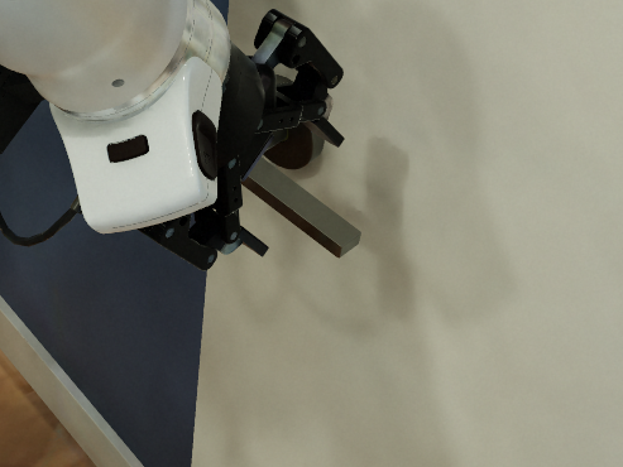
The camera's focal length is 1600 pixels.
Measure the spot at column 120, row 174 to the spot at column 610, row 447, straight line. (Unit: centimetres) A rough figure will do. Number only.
43
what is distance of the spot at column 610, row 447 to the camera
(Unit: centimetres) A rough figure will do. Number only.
103
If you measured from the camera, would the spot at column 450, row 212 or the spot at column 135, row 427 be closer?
spot at column 450, row 212
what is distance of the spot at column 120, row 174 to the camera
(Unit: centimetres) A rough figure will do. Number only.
75
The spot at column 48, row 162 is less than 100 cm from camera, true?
Nope.
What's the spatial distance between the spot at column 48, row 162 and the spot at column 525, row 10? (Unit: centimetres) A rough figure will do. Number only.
100
